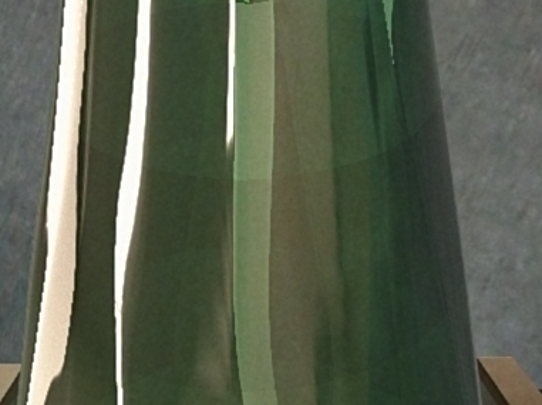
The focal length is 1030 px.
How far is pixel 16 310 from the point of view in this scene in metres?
0.652

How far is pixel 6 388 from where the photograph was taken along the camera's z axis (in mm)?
137

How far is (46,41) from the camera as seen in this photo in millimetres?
716

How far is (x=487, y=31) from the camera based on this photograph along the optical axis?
48.6 cm

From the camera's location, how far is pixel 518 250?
44.5 cm

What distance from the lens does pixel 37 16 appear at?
73.2 cm

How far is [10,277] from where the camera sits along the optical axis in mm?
666
